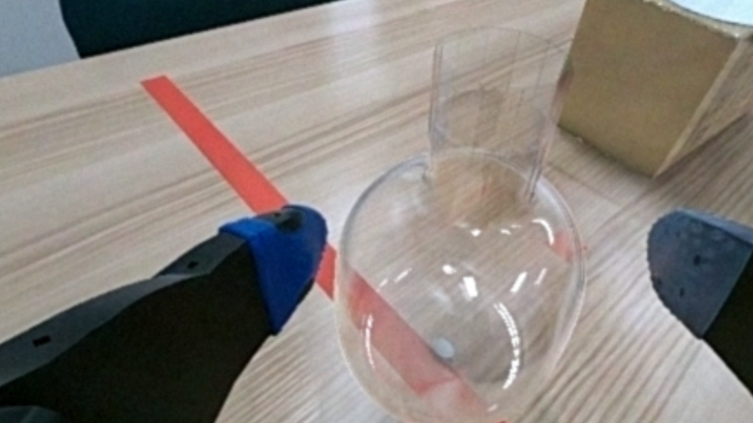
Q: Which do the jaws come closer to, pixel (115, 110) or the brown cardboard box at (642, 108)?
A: The brown cardboard box.
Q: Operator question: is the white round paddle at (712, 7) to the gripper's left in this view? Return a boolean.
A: False
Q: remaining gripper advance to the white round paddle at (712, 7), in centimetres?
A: 17.6 cm.
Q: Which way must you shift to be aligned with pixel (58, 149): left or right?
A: Left.
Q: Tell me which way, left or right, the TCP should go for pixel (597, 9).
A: Right.
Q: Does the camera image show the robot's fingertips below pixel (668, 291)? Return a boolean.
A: False.
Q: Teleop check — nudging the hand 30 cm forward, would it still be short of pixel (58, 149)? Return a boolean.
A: False
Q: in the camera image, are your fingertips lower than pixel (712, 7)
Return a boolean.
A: True.
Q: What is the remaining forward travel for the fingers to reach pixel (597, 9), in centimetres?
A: 20.4 cm.
